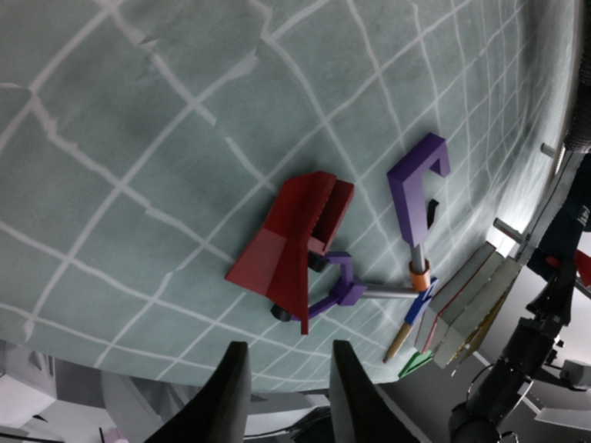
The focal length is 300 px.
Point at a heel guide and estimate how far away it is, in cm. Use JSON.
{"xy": [314, 219], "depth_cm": 12.0}
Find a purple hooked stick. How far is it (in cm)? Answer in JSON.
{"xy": [404, 197], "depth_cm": 18.1}
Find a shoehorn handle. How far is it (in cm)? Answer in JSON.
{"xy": [413, 312], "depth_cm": 38.1}
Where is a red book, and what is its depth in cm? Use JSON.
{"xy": [429, 320], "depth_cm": 45.3}
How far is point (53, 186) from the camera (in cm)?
7.7
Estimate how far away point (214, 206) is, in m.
0.122
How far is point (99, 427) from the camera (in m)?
0.296
